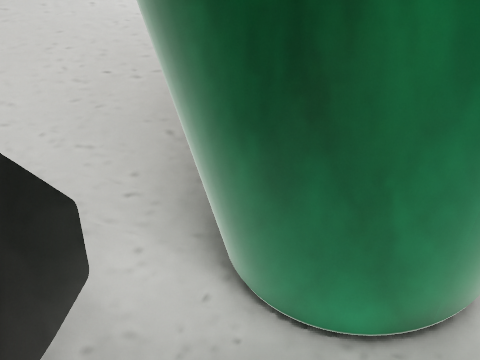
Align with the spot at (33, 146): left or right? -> left
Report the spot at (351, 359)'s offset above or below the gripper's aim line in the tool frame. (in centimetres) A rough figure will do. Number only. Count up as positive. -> -3
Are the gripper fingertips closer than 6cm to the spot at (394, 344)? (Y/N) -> Y.
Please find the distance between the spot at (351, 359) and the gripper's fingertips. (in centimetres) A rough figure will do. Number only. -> 3
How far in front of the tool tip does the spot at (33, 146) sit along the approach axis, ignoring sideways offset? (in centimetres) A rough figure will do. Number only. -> 6
